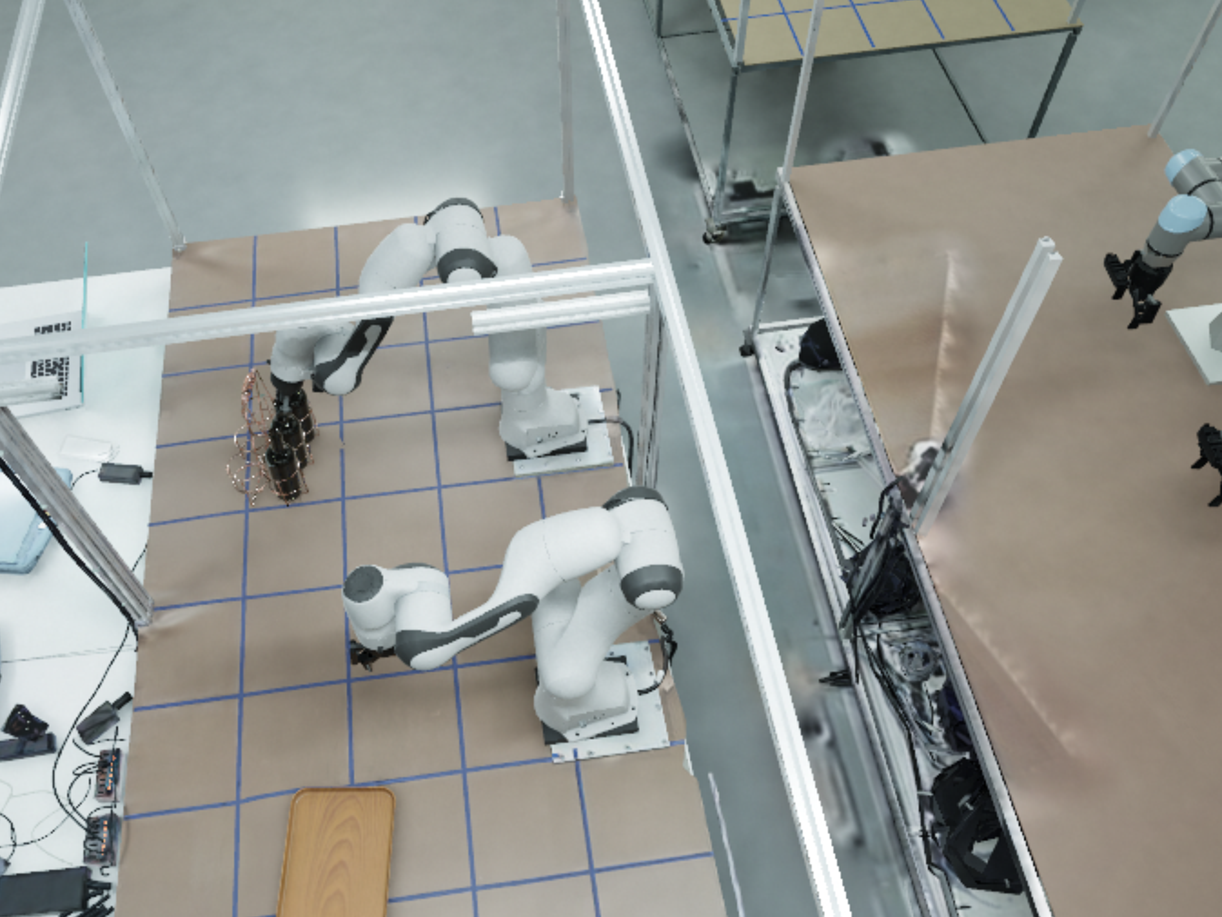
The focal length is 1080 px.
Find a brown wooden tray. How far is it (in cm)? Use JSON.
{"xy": [336, 892], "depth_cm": 216.2}
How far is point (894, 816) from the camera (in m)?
2.88
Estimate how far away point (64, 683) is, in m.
2.53
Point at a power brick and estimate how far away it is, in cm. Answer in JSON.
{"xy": [60, 894], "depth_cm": 223.0}
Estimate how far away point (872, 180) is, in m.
3.25
